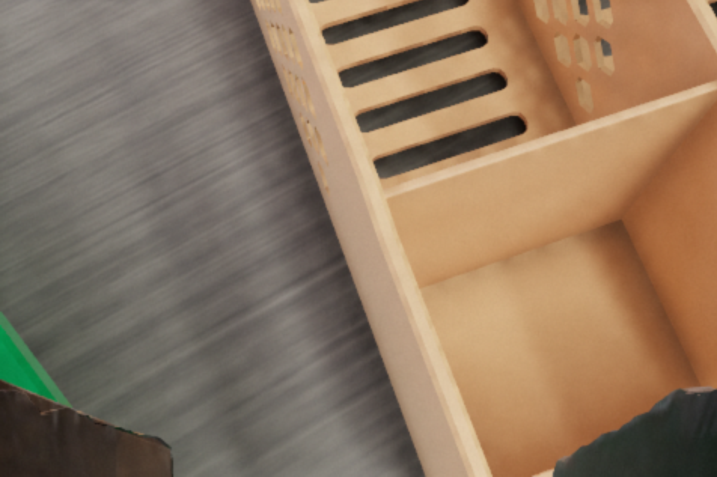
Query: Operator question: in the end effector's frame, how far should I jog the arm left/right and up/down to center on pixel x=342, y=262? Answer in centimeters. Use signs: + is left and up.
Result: +1.2, -5.5
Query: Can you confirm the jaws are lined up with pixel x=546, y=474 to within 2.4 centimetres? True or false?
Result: False.
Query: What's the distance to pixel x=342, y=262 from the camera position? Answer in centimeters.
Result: 26.6
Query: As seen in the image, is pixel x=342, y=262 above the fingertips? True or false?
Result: True.
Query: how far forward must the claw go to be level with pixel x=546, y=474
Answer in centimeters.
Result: 5.2
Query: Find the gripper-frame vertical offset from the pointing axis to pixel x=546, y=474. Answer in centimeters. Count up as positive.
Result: -4.6
